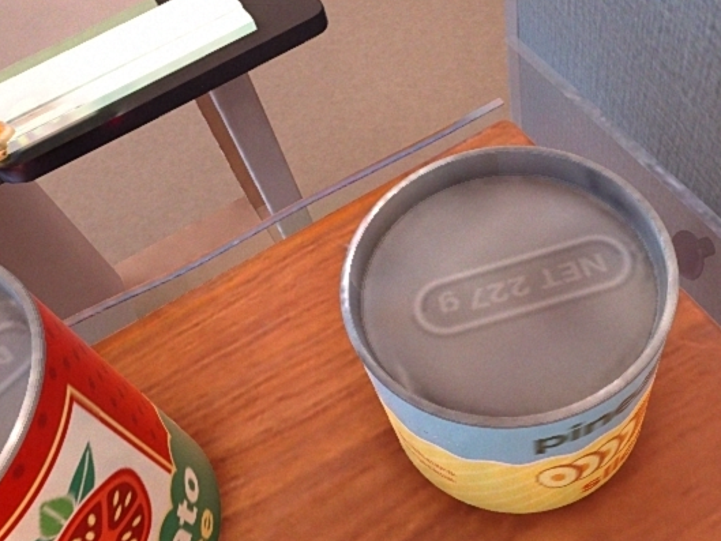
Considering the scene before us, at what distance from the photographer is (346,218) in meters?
0.232

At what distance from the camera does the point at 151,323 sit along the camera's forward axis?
225 millimetres

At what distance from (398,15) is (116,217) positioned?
0.662 metres

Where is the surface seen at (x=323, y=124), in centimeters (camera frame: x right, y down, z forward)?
(-6.5, -26.1, 130.3)

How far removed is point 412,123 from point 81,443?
3.852 feet

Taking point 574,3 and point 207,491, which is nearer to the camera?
point 207,491

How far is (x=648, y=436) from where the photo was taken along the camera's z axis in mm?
173

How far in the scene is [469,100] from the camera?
1.261 metres

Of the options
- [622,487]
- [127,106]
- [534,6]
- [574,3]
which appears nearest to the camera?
[622,487]

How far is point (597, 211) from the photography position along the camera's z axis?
153 millimetres

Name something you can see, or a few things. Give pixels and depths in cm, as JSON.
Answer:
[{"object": "tomato sauce can", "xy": [109, 534], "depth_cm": 13.9}]

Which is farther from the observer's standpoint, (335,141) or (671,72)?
(335,141)

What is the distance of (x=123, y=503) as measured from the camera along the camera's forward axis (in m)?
0.141

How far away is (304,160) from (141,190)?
300 millimetres

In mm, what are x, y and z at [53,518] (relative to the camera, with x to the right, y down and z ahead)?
(-52, 42, 124)

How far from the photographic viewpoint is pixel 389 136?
1253mm

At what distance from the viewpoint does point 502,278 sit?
149 mm

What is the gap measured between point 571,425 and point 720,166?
0.778ft
